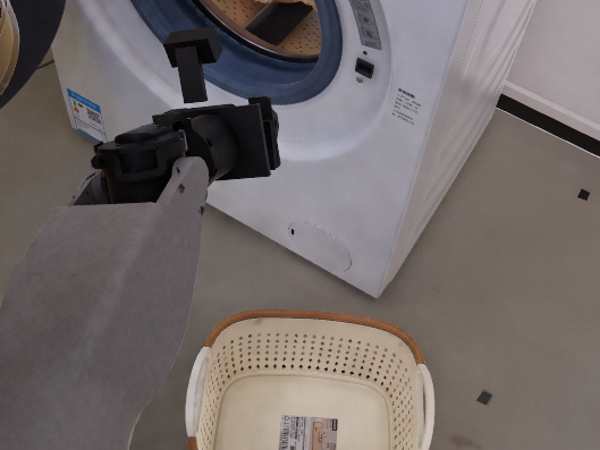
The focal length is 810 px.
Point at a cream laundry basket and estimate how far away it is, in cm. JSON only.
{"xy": [334, 448], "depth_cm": 111.3}
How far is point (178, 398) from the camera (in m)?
1.140
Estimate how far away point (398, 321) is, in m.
1.258
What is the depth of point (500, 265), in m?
1.345
